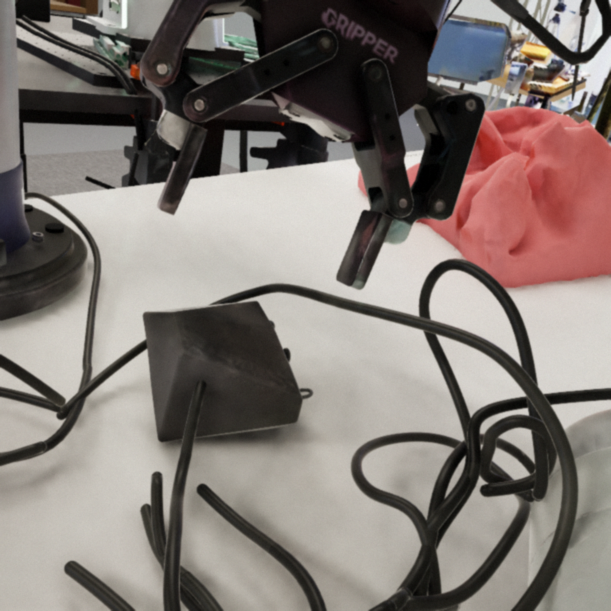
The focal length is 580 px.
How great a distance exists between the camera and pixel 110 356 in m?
0.284

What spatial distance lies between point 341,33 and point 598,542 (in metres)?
0.209

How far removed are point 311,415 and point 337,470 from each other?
36 millimetres

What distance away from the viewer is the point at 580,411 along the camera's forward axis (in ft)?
1.013

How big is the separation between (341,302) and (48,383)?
139 mm

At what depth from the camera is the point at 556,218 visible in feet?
1.623

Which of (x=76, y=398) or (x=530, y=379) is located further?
(x=76, y=398)

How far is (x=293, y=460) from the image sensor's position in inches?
9.46

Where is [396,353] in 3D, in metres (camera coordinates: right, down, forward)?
(0.052, 0.027, 0.332)

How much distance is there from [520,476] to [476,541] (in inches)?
1.93

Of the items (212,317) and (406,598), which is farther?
(212,317)

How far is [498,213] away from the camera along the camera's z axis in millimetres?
451

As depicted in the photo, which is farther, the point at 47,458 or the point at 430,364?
the point at 430,364

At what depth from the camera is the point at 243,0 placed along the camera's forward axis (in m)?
0.232

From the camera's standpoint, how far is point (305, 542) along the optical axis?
0.670 ft

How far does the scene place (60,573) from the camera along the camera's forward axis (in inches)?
7.04

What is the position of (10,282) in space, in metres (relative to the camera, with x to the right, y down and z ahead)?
(-0.150, -0.012, 0.298)
